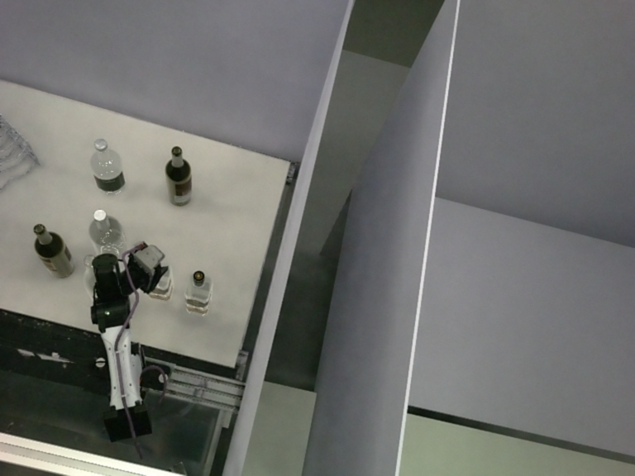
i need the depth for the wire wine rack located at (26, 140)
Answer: approx. 179 cm
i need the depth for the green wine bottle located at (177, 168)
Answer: approx. 176 cm
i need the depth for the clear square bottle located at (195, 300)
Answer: approx. 168 cm
